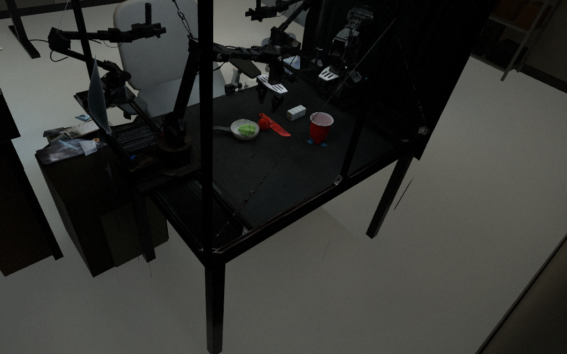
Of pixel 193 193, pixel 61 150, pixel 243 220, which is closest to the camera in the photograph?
pixel 243 220

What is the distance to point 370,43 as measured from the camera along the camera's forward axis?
1.93 meters

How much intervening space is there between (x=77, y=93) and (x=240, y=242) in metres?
0.99

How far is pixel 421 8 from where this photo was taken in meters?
1.61

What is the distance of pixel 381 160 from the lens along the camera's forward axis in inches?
63.24

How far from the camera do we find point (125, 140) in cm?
152.5

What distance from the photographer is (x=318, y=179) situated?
1.50 metres

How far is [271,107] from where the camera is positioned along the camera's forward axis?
5.984ft

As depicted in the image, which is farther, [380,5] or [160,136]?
[380,5]

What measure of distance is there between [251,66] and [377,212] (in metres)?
1.09

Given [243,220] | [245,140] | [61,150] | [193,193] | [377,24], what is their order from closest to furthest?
1. [243,220]
2. [193,193]
3. [245,140]
4. [61,150]
5. [377,24]

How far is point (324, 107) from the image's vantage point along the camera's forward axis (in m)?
1.88

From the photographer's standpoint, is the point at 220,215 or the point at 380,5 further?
the point at 380,5

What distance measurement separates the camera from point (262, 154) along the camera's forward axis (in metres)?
1.56

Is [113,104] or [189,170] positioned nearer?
[189,170]

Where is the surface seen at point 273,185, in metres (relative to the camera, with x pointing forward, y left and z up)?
(1.444, 0.036, -0.030)

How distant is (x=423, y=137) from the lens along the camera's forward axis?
5.905 ft

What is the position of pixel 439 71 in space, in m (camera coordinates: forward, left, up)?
(1.652, -0.673, 0.456)

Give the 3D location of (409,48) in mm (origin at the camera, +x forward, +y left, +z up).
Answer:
(1736, -570, 582)

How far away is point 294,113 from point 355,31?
18.14 inches

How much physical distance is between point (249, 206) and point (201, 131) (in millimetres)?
555

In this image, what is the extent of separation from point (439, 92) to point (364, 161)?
0.45 metres

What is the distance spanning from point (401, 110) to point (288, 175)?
29.63 inches
